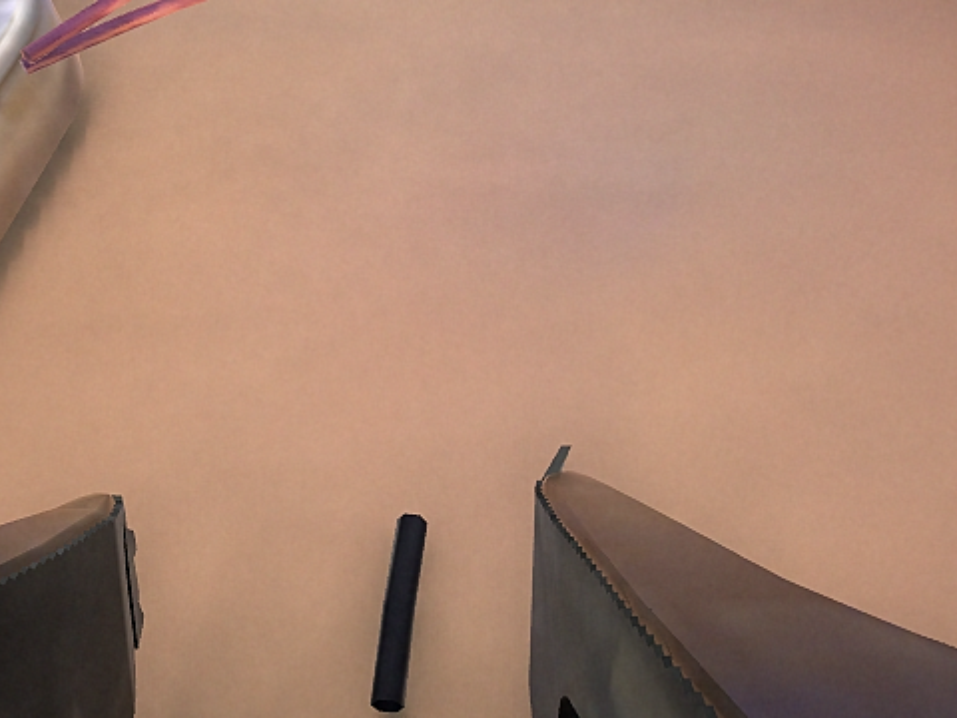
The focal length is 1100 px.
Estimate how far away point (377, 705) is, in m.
0.094
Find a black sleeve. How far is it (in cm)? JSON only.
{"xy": [387, 651], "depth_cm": 9.5}
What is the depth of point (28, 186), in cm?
14.0
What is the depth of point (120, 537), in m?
0.079
